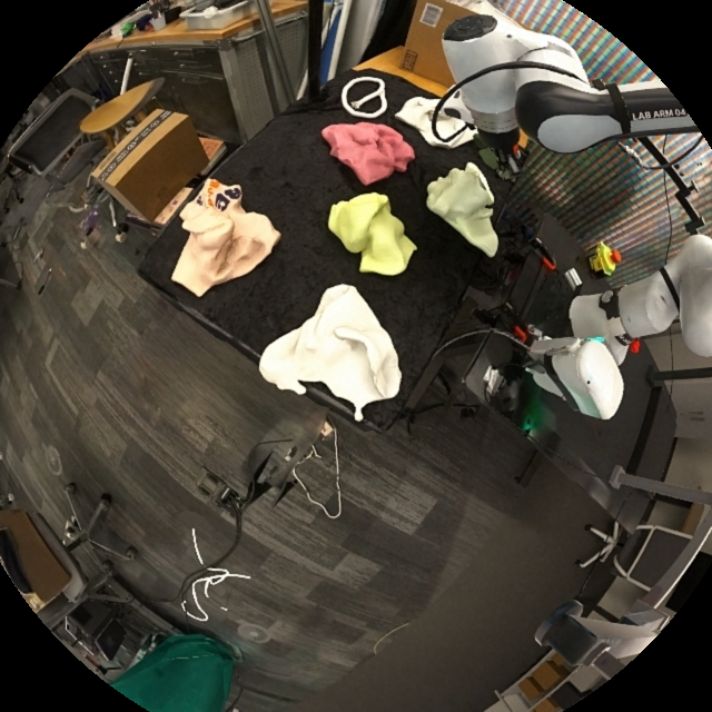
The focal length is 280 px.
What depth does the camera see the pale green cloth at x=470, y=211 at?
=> 19 inches.
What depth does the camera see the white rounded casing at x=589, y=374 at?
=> 14 inches.
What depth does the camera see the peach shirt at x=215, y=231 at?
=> 15 inches.
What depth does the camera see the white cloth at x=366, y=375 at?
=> 17 inches.
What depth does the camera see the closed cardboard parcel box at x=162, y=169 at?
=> 25 inches.
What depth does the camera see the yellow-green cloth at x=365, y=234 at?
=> 17 inches.
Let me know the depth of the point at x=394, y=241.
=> 18 inches.
